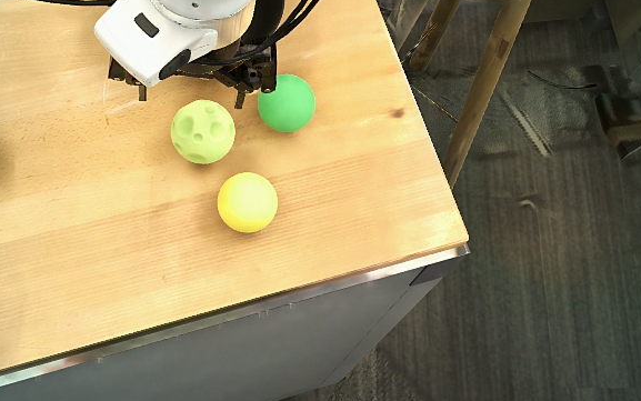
Range to the light green ball seen at (211, 136)? Reply in plain English.
Answer: Roughly 99.4 centimetres.
What is the distance between the camera and the yellow ball seen at (239, 194)? Reply in plain English.
Answer: Maybe 97.9 centimetres.
So how far away from us is the wooden stool seen at (424, 48) in this picture? Reply in plain English.
Answer: It's about 205.1 centimetres away.
what is distance of point (536, 19) to the camera
Reply in plain English.
Answer: It's about 218.2 centimetres away.
Give me the depth of point (450, 217). Reply in plain English.
Answer: It's roughly 107.5 centimetres from the lens.
If I'm looking through this camera, how far away is point (313, 157)? Reply in plain English.
Answer: I'd say 107.2 centimetres.
